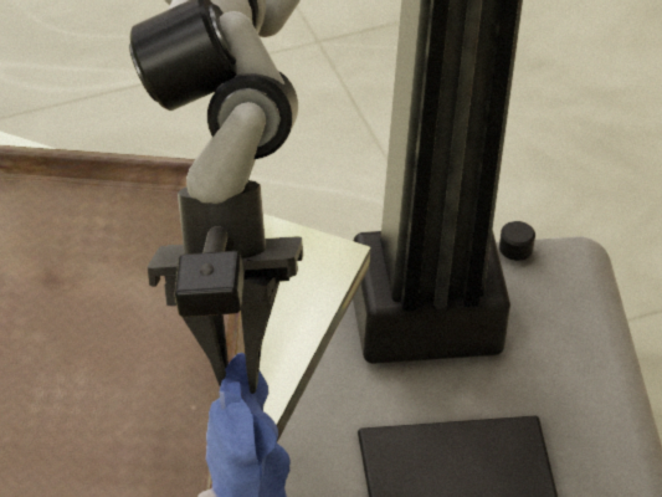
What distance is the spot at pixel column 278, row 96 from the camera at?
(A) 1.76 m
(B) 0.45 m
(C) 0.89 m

(A)

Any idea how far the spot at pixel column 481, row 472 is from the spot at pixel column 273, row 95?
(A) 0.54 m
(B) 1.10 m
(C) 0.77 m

(B)

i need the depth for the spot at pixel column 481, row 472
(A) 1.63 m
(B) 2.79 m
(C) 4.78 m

(B)

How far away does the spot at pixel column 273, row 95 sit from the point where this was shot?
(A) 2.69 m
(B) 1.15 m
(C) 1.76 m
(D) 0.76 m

(C)

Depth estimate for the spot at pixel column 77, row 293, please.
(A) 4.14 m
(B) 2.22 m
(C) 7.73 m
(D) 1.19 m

(B)

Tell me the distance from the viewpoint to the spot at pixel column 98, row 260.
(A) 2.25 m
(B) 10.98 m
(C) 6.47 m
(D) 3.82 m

(A)

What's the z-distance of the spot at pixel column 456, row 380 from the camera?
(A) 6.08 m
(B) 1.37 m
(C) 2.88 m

(C)

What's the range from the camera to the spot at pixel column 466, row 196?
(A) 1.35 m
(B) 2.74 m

(B)

